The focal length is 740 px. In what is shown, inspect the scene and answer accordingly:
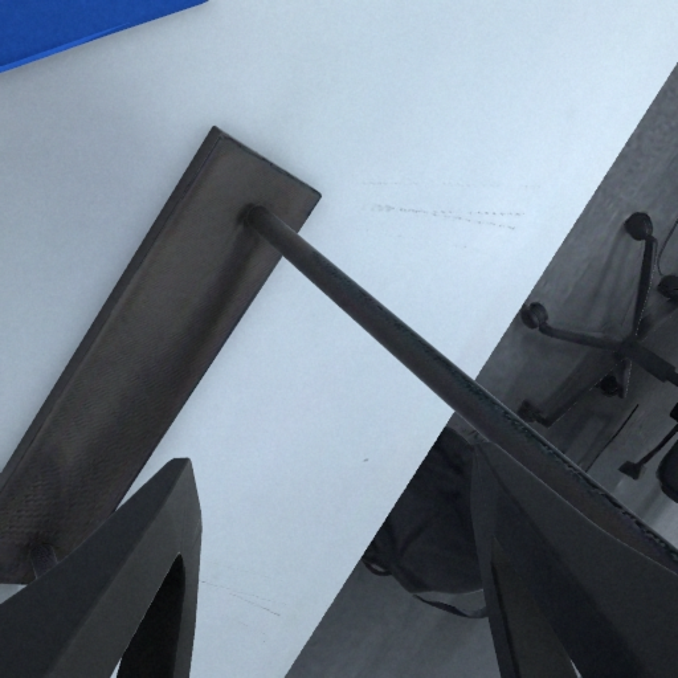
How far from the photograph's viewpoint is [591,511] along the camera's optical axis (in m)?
0.25

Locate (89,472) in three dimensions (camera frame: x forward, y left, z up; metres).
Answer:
(0.492, 0.165, -0.088)

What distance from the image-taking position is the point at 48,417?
1.486 feet

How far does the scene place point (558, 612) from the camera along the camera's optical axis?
7.8 cm

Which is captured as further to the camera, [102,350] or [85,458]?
[85,458]

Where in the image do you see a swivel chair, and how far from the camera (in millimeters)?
(535, 314), 1967 millimeters

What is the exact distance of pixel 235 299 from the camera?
480 millimetres

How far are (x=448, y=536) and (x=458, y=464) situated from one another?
185 millimetres

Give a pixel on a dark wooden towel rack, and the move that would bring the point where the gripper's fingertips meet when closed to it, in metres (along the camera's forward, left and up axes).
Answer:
(138,322), offset (0.332, 0.121, 0.032)

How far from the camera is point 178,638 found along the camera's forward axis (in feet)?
0.33

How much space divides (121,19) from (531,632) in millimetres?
352

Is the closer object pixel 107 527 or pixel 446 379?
pixel 107 527

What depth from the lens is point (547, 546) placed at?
80mm

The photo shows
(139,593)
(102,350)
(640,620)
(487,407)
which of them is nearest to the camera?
(640,620)

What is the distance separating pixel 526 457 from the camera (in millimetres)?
276

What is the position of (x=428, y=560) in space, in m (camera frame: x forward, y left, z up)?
(1.890, -0.227, -0.564)

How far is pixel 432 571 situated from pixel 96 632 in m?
1.93

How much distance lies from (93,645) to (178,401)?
0.44 metres

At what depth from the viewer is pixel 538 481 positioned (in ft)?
0.32
